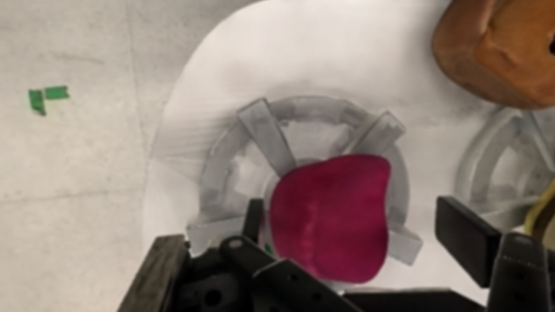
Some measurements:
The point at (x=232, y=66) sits 18.4 centimeters from the camera.
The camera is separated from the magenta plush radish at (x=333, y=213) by 15.1 centimeters.
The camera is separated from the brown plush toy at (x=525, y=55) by 13.9 centimeters.
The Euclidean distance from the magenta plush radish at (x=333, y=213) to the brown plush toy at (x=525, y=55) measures 11.4 centimeters.
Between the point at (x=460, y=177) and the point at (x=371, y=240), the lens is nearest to the point at (x=371, y=240).
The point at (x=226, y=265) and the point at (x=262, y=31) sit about 13.1 centimeters from each other.
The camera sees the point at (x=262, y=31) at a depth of 18.0 centimeters.
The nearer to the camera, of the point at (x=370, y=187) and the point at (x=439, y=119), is the point at (x=370, y=187).
